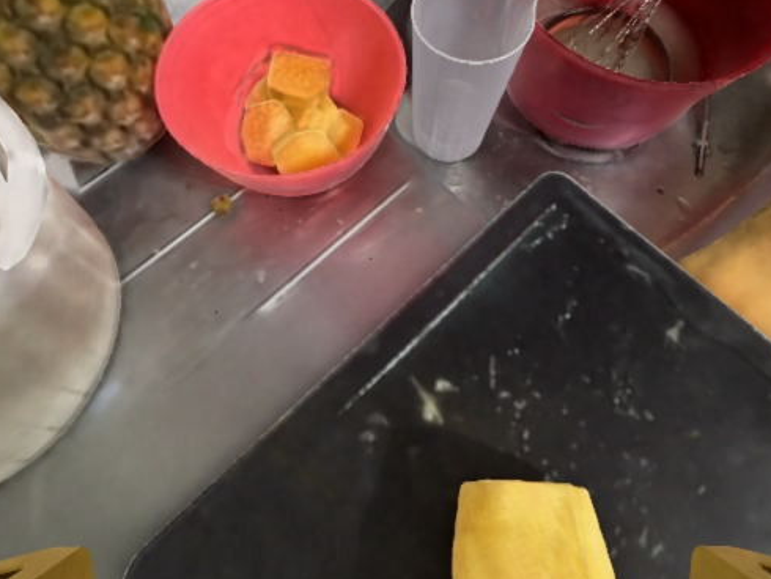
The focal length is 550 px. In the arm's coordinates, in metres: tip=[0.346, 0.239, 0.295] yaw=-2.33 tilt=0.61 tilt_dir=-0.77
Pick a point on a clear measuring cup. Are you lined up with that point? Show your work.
Clear measuring cup: at (493, 11)
Spot straight below the gripper: (386, 503)
Error right in the image ≈ 0.082 m
Error up in the image ≈ 0.335 m
Image right, in the arm's axes = (cos(yaw), sin(yaw)) = (cos(-2.33), sin(-2.33)) = (-0.688, -0.725)
Image up, in the arm's axes = (-sin(yaw), cos(yaw)) = (0.725, -0.688)
Move = error right · image right + error up · image up = 0.082 · (-0.688, -0.725) + 0.335 · (0.725, -0.688) = (0.186, -0.290) m
New position = tip + move = (0.346, 0.239) + (0.186, -0.290) = (0.532, -0.051) m
Distance to move = √(0.186² + (-0.290)²) = 0.345 m
Lined up (within 0.02 m)? 0.345 ≥ 0.02, so no
